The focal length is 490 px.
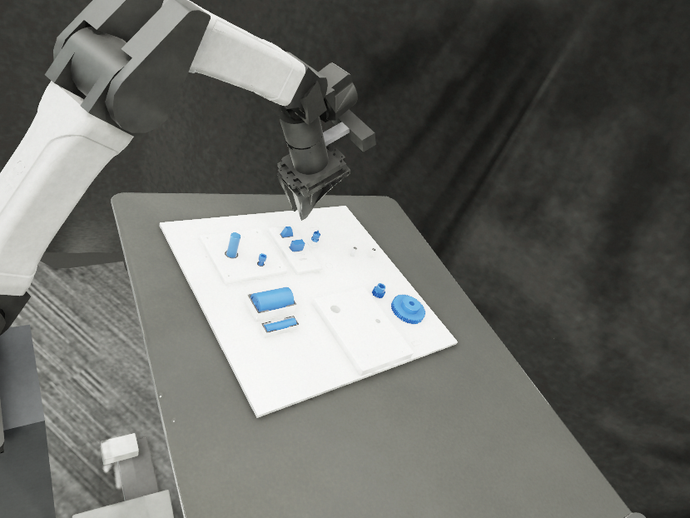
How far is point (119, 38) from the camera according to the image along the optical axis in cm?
46.3

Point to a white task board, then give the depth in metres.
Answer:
[349,348], 0.735 metres

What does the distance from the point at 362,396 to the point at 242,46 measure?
0.475m

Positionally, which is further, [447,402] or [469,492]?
[447,402]

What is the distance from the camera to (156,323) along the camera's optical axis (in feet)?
2.253

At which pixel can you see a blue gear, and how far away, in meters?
(412,310), 0.838 meters

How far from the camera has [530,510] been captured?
64.9 centimetres

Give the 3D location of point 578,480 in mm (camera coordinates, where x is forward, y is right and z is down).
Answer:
(714, 352, 334)

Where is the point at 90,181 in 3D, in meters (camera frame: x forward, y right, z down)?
(0.488, -0.245, -0.073)

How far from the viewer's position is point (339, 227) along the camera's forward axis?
38.74 inches

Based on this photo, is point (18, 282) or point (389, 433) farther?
point (389, 433)

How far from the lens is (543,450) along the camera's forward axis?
2.416ft

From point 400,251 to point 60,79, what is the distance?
26.83 inches

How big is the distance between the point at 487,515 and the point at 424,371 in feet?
0.749

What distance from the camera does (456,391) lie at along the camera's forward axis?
0.769 m

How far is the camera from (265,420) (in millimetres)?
628

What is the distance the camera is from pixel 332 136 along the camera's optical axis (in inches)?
30.57

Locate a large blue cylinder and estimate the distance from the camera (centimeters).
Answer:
(272,296), 73.8 centimeters

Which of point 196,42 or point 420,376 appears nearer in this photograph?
point 196,42
